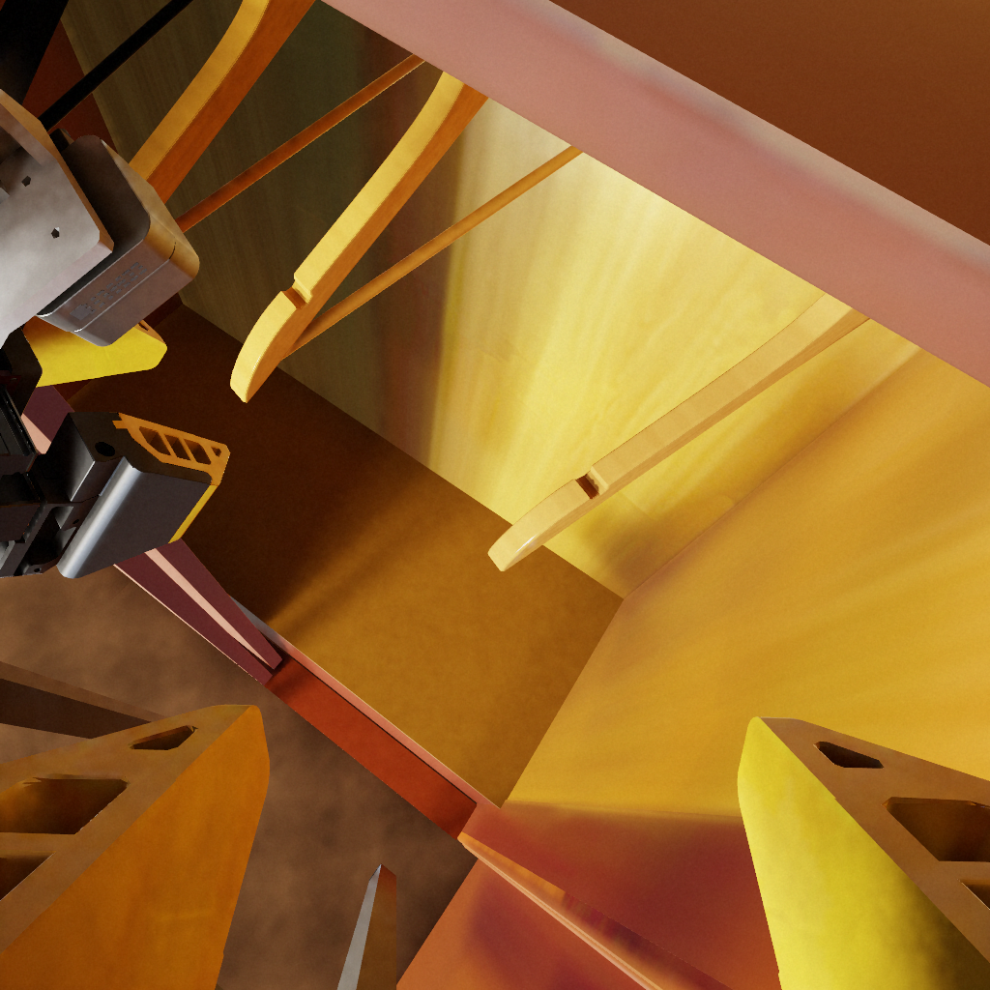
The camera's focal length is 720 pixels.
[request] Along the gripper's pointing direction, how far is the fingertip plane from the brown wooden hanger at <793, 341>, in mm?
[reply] Around 281 millimeters to go.
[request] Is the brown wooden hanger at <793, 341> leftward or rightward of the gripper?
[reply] Going by the photo, right.
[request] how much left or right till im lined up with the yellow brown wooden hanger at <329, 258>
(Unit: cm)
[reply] 9.7 centimeters to the left.
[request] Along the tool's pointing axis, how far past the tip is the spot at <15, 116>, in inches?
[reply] The spot at <15, 116> is 5.4 inches ahead.
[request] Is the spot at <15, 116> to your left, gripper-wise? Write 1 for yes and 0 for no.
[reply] 1
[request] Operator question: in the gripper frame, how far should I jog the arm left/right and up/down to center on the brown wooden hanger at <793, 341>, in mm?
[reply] Move the gripper 140 millimeters to the right and 25 millimeters down.
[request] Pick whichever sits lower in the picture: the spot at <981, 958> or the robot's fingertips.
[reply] The spot at <981, 958> is lower in the picture.
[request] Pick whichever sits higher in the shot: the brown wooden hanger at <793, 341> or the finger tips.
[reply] The brown wooden hanger at <793, 341> is higher in the shot.
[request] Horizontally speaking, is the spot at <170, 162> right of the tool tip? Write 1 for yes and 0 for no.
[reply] 0
